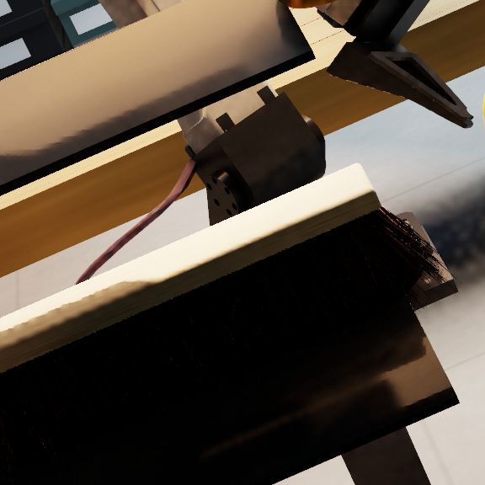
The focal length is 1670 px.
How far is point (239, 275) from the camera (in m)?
0.76
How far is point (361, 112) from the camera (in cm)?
237.6
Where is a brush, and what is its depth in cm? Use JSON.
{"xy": [343, 280], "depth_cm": 76.2}
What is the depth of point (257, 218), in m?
0.77
